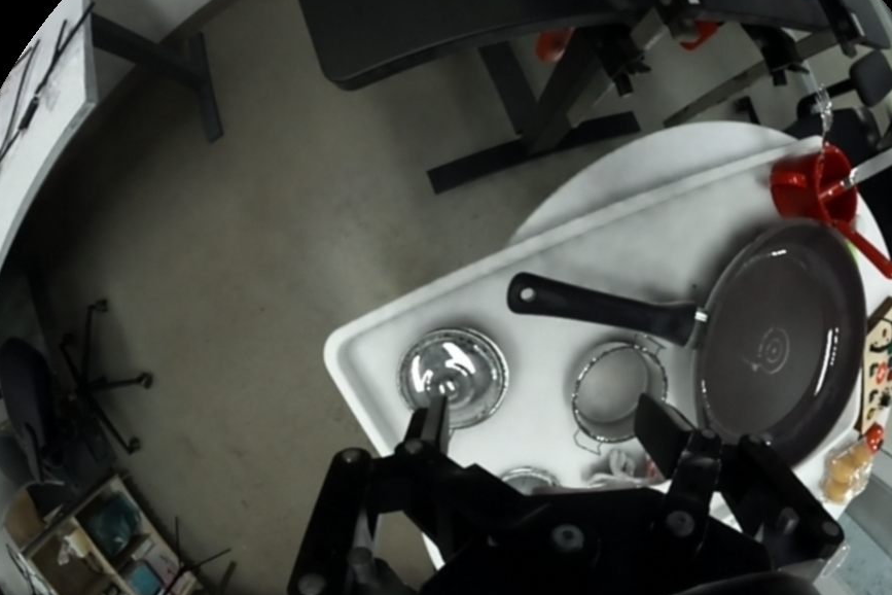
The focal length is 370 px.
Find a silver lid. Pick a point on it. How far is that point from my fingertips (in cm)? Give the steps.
Where the fingertips would meet: pixel (541, 403), depth ≈ 16.7 cm
Silver lid: pixel (430, 370), depth ≈ 31.4 cm
Forward = object depth - fingertip depth = 31.4 - 16.7 = 14.7 cm
Right of the fingertips ≈ -6.7 cm
Down from the fingertips ≈ -0.8 cm
Straight-line distance = sqrt(forward^2 + right^2 + down^2) = sqrt(14.7^2 + (-6.7)^2 + (-0.8)^2) = 16.2 cm
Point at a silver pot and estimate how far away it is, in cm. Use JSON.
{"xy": [596, 410], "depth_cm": 36.9}
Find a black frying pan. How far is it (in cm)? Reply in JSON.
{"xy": [777, 291], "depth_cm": 33.0}
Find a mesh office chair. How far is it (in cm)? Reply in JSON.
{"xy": [56, 423], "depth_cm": 67.0}
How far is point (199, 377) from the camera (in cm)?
113.6
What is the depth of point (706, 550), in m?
0.07
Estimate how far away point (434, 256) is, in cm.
103.9
